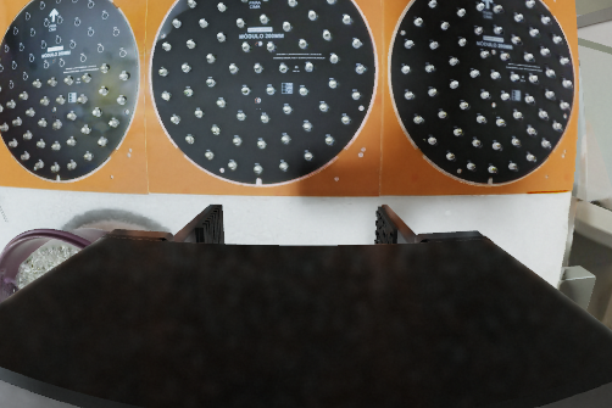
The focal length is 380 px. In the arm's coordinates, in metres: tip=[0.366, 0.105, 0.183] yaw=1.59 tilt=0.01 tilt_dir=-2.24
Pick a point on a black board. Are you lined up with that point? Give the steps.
Black board: pixel (60, 73)
Going straight down, the gripper lands at: (303, 182)
Gap right in the image ≈ -0.229 m
Gap up in the image ≈ 0.098 m
Image right, in the arm's axes = (cos(yaw), sin(yaw)) = (cos(1.59), sin(1.59)) = (-0.019, 1.000)
Image up, in the arm's axes = (-sin(yaw), cos(yaw)) = (-1.000, -0.019)
Move = gap right × image right + gap up × image up = -0.229 × (-0.019, 1.000) + 0.098 × (-1.000, -0.019) = (-0.094, -0.231) m
New position = tip + move = (0.366, 0.105) + (-0.094, -0.231) = (0.272, -0.126) m
Distance to move = √((-0.094)² + (-0.231)²) = 0.249 m
Lined up (within 0.02 m)? 0.249 ≥ 0.02, so no
